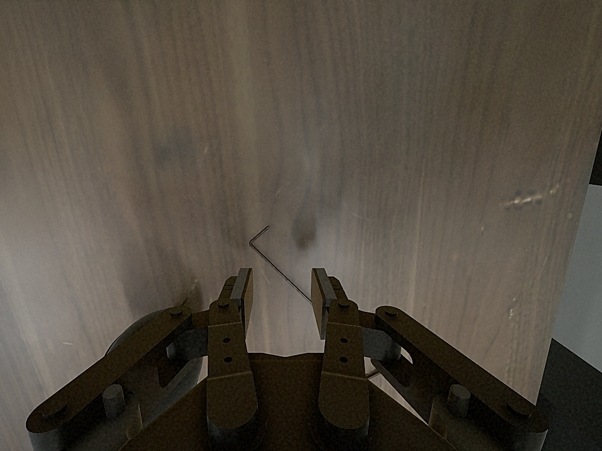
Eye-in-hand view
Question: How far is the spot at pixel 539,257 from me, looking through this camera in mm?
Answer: 215

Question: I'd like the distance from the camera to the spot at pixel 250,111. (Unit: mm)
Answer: 172

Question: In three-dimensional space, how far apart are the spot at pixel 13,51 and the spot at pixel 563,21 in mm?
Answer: 311

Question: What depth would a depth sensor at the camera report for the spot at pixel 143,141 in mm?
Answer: 170

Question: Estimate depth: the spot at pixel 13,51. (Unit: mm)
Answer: 151

